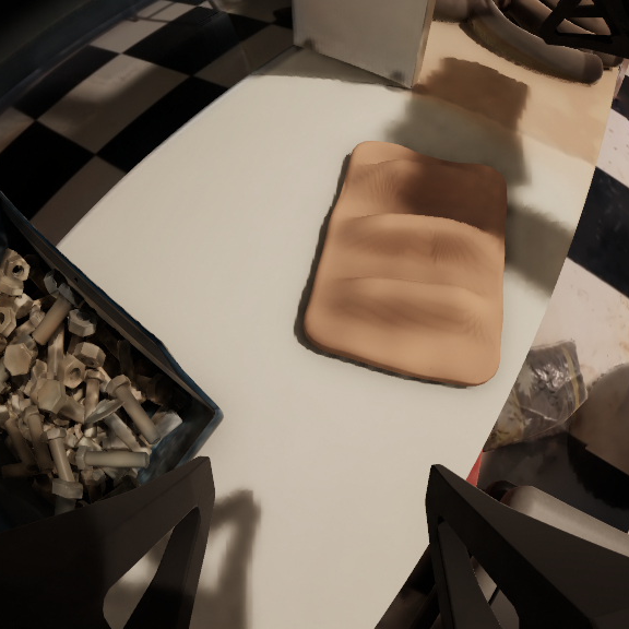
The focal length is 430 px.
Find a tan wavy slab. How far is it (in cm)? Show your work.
Location: (415, 212)
Opposite edges: (324, 241), (503, 283)
Span in pixels = √((503 − 324)² + (283 − 241)²) = 184 px
Physical span ≈ 10.3 cm
Depth = focal length × physical span ÷ span in pixels = 430 × 10.3 ÷ 184 = 24.1 cm
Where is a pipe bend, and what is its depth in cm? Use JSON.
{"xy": [513, 46], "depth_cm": 34.2}
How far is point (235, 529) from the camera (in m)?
0.181
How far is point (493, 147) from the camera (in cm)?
29.5
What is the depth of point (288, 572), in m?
0.174
